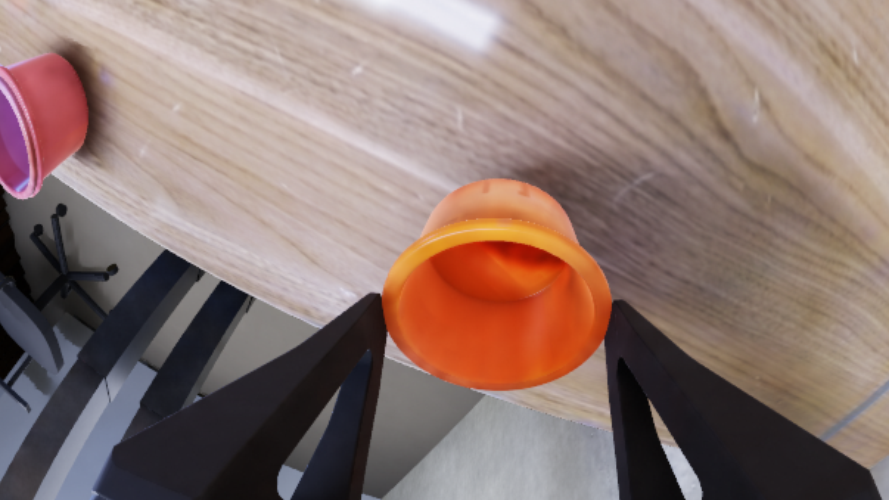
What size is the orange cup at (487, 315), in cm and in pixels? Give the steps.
Actual size ≈ 6.0 cm
Opposite edges: (440, 378), (565, 212)
Size in pixels = √((565 - 440)² + (378 - 212)²) = 208 px
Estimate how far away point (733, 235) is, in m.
0.174
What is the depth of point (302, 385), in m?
0.063
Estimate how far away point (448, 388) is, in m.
1.616
